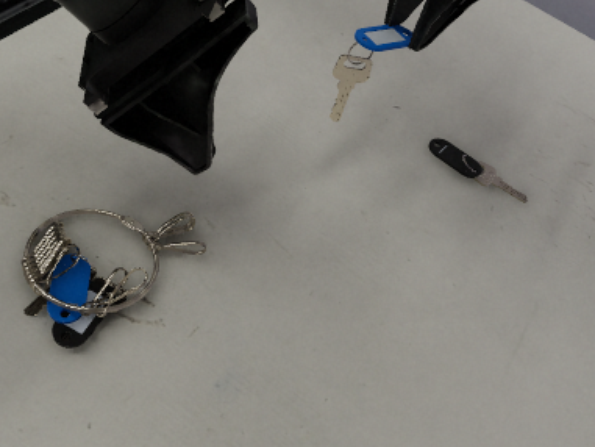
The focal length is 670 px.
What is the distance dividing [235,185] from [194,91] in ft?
0.445

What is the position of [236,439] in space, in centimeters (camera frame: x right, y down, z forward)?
(-3.5, 12.3, 37.8)

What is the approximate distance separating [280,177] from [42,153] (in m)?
0.175

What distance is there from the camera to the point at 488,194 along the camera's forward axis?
574 millimetres

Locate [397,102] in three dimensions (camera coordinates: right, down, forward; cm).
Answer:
(8.7, -10.7, 61.2)

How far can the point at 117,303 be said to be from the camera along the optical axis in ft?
1.313

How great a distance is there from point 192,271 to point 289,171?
0.126 m

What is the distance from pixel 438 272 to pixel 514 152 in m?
0.176

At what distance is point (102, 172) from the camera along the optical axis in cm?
46.1

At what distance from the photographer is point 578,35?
2.571 feet

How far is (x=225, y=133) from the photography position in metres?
0.522

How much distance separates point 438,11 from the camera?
418 millimetres

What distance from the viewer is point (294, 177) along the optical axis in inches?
20.35

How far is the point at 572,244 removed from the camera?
0.568m
